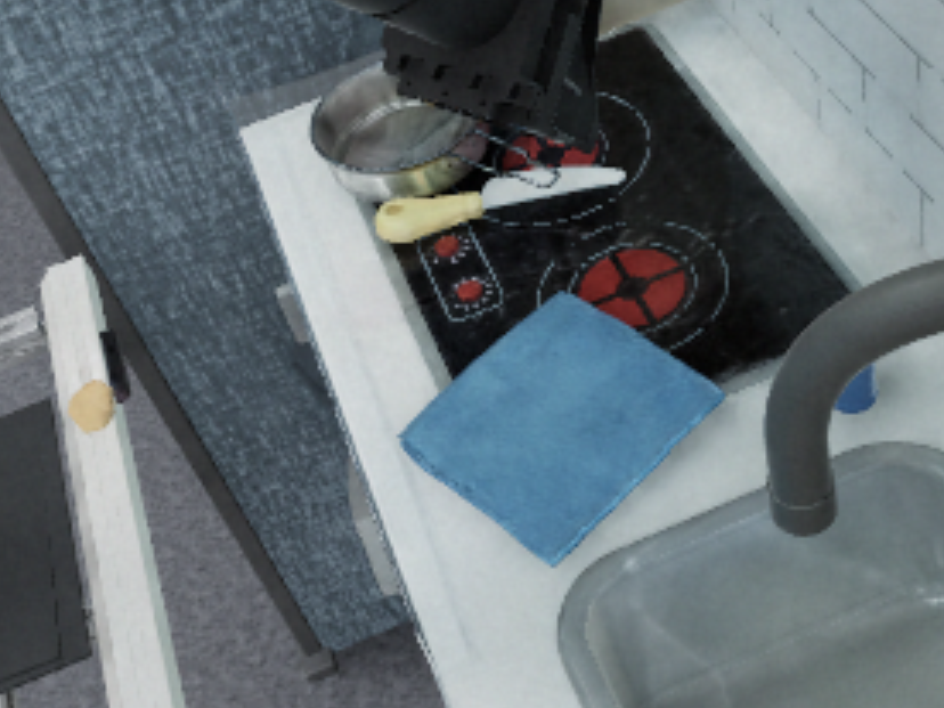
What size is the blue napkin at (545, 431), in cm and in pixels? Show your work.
Real size ≈ 11.0 cm
Opposite edges: (472, 505), (642, 335)
Size in the image = sqrt((642 - 472)^2 + (505 - 335)^2) = 240 px
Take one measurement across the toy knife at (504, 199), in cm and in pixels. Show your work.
Real size ≈ 13.0 cm
Opposite edges: (376, 226), (625, 174)
Size in the image = sqrt((625 - 376)^2 + (226 - 174)^2) = 254 px
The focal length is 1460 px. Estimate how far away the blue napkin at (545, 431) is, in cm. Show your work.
Depth = focal length * real size / size in the image = 1460 * 11.0 / 240 = 66.9 cm
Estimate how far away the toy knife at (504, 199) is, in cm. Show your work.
Depth = focal length * real size / size in the image = 1460 * 13.0 / 254 = 74.7 cm
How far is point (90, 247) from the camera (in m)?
0.979
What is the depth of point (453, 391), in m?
0.667
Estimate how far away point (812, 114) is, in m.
0.751
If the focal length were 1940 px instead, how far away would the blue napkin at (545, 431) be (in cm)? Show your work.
Depth = focal length * real size / size in the image = 1940 * 11.0 / 240 = 88.9 cm
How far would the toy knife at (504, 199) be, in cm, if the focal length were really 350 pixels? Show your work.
Depth = focal length * real size / size in the image = 350 * 13.0 / 254 = 17.9 cm
